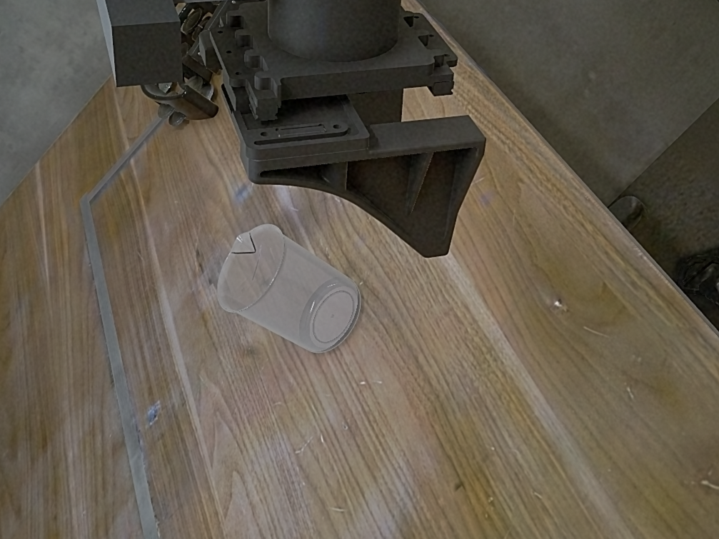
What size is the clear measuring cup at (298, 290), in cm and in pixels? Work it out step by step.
Actual size: about 11.6 cm
Edge pixels: (227, 256), (356, 319)
Apparent size = sqrt((356 - 227)^2 + (319 - 256)^2) = 144 px
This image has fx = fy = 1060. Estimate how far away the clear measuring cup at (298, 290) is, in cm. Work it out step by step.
Depth = focal length * actual size / apparent size = 1060 * 11.6 / 144 = 85.4 cm
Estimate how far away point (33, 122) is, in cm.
151.3
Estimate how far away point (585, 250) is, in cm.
72.0
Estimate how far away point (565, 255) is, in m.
0.730
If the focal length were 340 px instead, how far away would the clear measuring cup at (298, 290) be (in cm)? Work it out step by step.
Depth = focal length * actual size / apparent size = 340 * 11.6 / 144 = 27.4 cm
